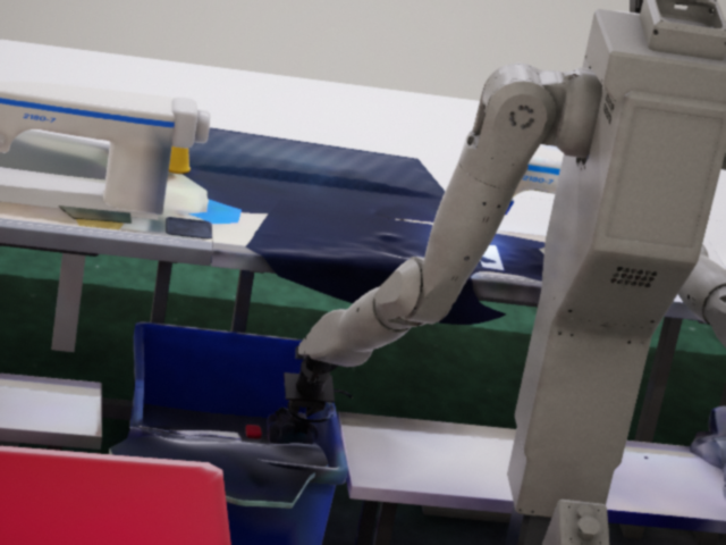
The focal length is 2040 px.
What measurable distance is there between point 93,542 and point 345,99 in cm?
266.9

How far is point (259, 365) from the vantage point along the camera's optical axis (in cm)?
459.3

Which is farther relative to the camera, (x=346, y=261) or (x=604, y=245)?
(x=346, y=261)

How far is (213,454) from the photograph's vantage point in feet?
13.17

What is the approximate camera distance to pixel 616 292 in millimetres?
3505

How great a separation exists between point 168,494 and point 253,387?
1.59 metres

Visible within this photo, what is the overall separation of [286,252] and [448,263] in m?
0.78

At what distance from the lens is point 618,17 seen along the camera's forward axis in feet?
11.06

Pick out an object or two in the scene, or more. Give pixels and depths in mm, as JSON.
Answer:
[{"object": "small tray", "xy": [185, 229], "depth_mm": 4379}, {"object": "navy panel", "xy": [290, 167], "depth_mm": 4793}, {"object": "dark green offcut", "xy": [93, 214], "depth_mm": 4372}, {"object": "bright blue cloth", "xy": [222, 214], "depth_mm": 4497}]

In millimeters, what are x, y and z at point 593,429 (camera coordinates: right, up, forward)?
(421, -286, 3713)

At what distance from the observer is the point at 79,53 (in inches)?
211.37

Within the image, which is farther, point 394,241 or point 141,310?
point 141,310

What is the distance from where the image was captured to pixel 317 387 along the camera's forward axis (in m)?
4.17

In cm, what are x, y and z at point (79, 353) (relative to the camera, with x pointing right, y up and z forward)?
(-74.1, -21.2, 533.1)

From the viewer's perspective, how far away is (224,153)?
4.82 m

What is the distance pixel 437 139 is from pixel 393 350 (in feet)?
2.39

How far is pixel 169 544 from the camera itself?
2.90 metres

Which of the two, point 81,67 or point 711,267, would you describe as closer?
point 711,267
